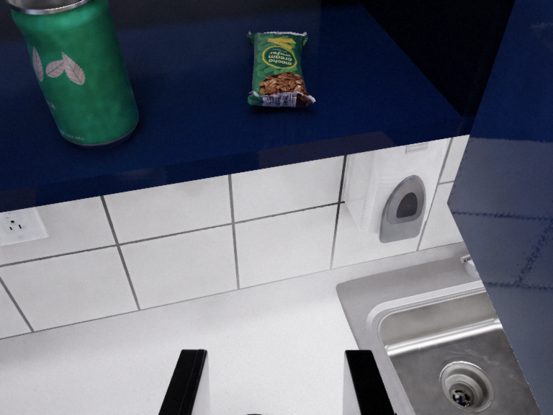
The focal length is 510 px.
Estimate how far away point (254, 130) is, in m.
0.378
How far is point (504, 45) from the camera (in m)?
0.324
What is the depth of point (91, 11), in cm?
29.6
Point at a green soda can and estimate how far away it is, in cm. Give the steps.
Pixel: (86, 75)
Endpoints: (37, 79), (123, 55)
Apparent size = √((123 − 37)² + (79 − 55)²) = 89 px
Physical size ≈ 5.5 cm
Distance = focal length × physical size / apparent size = 510 × 5.5 / 89 = 31.5 cm
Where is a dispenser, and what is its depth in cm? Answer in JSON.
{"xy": [393, 224], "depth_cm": 85.8}
